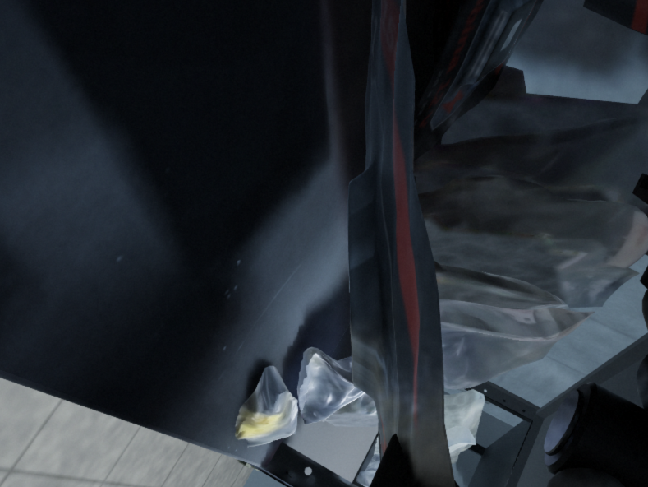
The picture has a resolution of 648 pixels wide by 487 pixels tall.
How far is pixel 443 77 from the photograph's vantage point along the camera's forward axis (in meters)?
0.391

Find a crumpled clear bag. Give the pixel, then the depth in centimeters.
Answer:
[318, 383], 50.0 centimeters

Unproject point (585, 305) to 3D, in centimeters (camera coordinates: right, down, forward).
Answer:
(31.9, 7.5, 69.9)

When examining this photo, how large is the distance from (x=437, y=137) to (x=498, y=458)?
1.640 meters

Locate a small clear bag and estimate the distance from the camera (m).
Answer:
(266, 409), 0.416 m

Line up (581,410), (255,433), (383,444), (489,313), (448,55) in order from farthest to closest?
(489,313)
(255,433)
(448,55)
(581,410)
(383,444)

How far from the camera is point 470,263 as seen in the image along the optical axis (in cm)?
66.0

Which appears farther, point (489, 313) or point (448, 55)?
point (489, 313)

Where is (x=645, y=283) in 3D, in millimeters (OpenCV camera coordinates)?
(187, 23, 330)

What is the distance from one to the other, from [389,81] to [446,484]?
124 millimetres

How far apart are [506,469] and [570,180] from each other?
1.270 metres

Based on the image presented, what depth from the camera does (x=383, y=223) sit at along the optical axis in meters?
0.179

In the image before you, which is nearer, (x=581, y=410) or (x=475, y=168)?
(x=581, y=410)

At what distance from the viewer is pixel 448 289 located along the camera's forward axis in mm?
551

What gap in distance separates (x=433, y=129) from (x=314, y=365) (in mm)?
209

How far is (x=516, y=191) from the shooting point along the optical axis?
20.99 inches

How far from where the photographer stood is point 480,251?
0.618 m

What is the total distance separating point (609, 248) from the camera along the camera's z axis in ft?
1.775

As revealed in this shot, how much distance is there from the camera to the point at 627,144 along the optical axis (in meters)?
0.537
